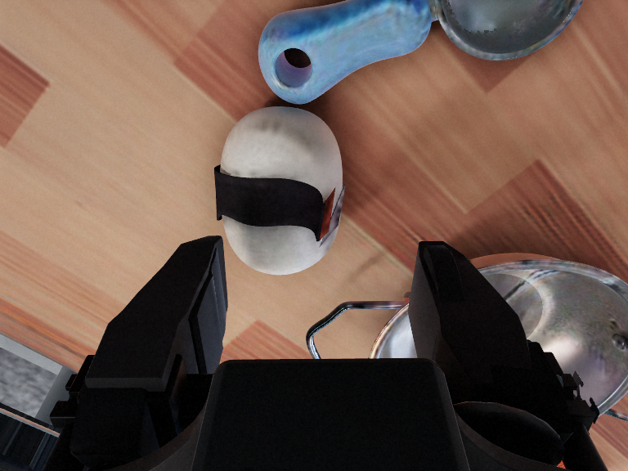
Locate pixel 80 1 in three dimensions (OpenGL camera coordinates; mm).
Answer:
(-65, 66, -137)

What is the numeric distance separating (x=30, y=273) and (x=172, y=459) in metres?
0.15

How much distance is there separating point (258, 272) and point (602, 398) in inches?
5.61

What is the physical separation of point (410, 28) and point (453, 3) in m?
0.02

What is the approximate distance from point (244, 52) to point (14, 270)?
0.12 meters

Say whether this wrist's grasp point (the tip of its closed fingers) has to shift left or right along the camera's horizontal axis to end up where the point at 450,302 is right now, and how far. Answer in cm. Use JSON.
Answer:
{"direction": "right", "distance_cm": 2.8}

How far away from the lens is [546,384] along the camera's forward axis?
8.5cm

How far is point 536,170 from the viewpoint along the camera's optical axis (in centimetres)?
16.7

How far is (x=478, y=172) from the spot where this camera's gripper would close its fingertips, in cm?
7.4

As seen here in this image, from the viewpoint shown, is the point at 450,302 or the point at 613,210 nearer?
the point at 450,302

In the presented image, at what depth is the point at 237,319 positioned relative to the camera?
0.20 m

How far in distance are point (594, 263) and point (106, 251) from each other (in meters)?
0.19

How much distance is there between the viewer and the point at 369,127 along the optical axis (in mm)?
158

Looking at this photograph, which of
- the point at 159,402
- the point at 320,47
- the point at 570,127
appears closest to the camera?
the point at 159,402

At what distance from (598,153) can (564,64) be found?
0.115 ft

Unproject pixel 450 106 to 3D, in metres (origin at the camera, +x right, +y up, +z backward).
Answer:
(0.043, 0.041, -0.155)

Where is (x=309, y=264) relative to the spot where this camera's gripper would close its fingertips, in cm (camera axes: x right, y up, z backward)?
(-0.2, 0.3, -1.6)

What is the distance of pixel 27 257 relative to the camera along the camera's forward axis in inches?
7.26

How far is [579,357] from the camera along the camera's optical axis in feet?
0.65

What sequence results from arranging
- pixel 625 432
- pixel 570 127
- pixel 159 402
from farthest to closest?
pixel 625 432 → pixel 570 127 → pixel 159 402

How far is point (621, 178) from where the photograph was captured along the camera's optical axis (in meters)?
0.17

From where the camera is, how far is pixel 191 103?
0.502ft

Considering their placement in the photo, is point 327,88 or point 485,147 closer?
point 327,88

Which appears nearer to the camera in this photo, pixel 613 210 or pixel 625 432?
pixel 613 210

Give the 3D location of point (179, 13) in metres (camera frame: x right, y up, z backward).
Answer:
(-0.038, 0.063, -0.139)

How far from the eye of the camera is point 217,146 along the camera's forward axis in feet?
0.53

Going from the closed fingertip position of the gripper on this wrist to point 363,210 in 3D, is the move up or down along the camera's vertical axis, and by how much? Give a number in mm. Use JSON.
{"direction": "up", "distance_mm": 21}
